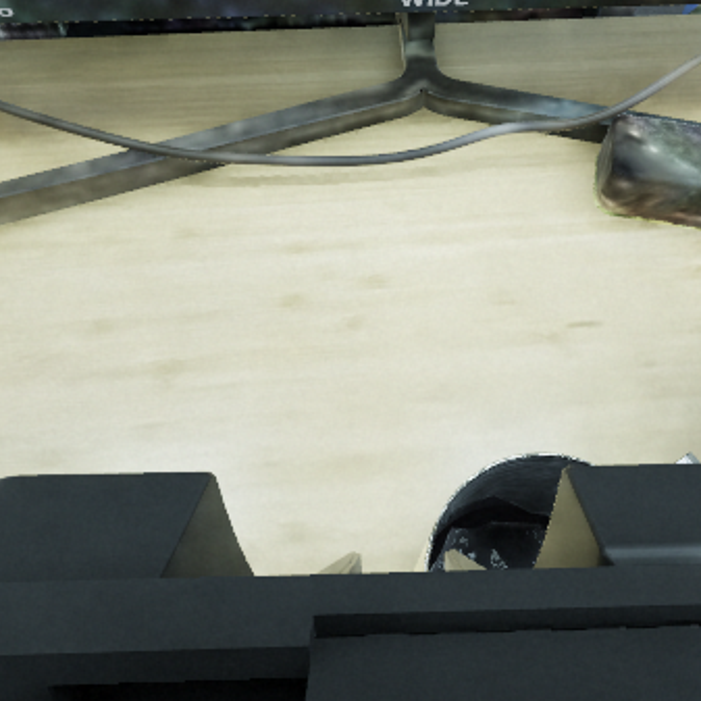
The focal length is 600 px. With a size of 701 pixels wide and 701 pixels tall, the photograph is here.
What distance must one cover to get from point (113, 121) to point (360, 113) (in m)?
0.148

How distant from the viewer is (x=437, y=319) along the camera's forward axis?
0.287m

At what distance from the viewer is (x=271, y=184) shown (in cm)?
33.5

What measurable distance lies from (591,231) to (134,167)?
245mm

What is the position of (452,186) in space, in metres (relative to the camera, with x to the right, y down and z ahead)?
(0.059, -0.093, 0.324)

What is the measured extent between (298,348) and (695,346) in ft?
0.618

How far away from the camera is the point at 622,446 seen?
0.822ft

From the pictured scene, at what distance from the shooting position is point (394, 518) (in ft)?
0.813

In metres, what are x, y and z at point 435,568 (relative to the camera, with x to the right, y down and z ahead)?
(0.034, 0.081, 0.232)

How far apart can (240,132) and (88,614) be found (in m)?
0.325

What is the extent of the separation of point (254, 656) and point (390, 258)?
0.906 feet

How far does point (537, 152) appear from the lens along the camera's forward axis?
1.084 feet

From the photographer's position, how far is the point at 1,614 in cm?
4.2

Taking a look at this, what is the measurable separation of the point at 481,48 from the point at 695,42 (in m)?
0.148

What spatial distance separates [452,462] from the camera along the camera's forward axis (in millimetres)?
255

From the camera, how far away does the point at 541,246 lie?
0.301 m

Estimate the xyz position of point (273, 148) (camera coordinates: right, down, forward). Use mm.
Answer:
(-41, -117, 342)

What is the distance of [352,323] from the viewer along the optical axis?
11.42 inches
